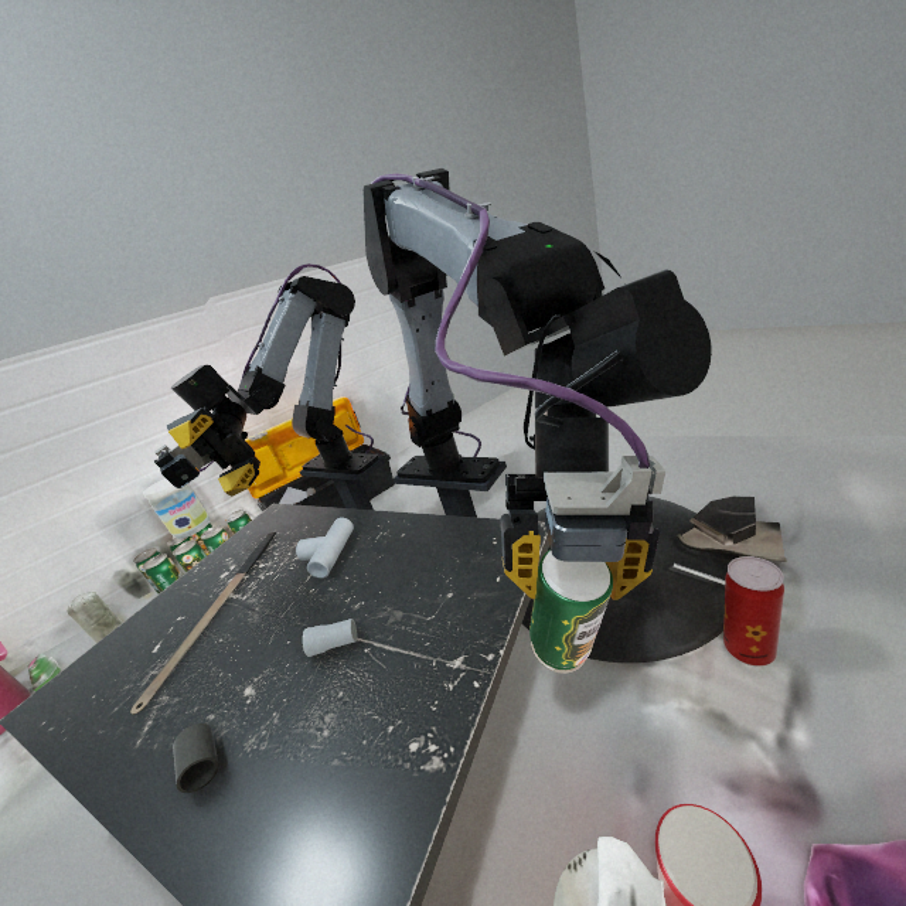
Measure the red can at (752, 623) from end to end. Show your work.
Real size ~ 14.4 cm
Edges: (751, 665), (755, 558)
Size in the image = sqrt((755 - 751)**2 + (665 - 558)**2) = 107 px
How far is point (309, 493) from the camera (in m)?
1.160
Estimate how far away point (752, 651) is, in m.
0.508
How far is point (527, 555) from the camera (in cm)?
30.3
